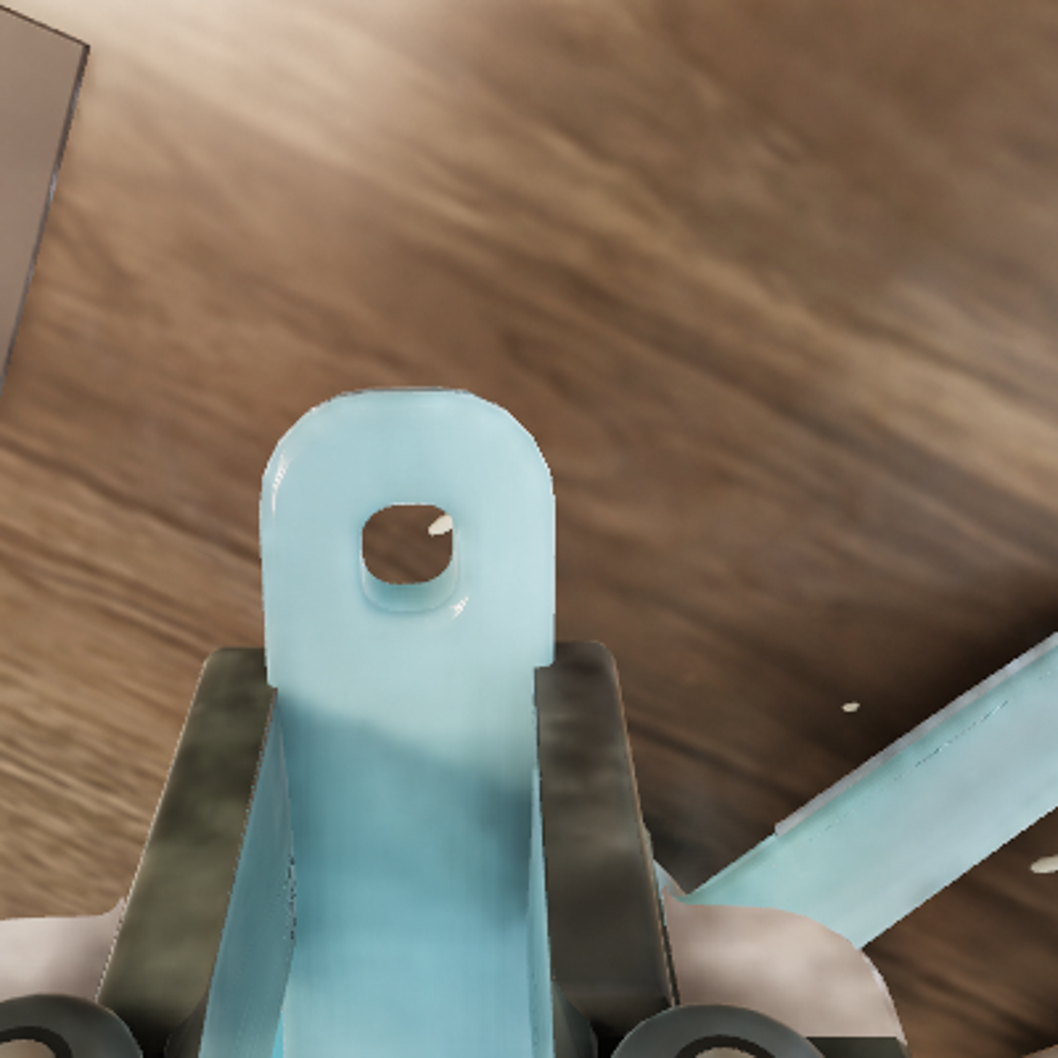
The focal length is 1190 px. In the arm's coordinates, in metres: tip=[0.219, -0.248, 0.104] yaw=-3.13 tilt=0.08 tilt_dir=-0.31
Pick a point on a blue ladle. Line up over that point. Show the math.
Blue ladle: at (919, 834)
Where the gripper would land: (476, 442)
Gap right in the image ~ 0.061 m
Gap up in the image ~ -0.047 m
Image right, in the arm's axes = (cos(yaw), sin(yaw)) = (cos(-3.13), sin(-3.13)) = (-1.000, -0.012)
Image up, in the arm's axes = (-sin(yaw), cos(yaw)) = (0.012, -1.000)
Move = gap right * image right + gap up * image up = 0.061 * (-1.000, -0.012) + (-0.047) * (0.012, -1.000) = (-0.062, 0.046) m
Target = tip + move = (0.219, -0.248) + (-0.062, 0.046) = (0.157, -0.202) m
Length of the move = sqrt((-0.062)**2 + 0.046**2) = 0.077 m
Lined up to begin with (within 0.02 m)? 0.077 >= 0.02, so no
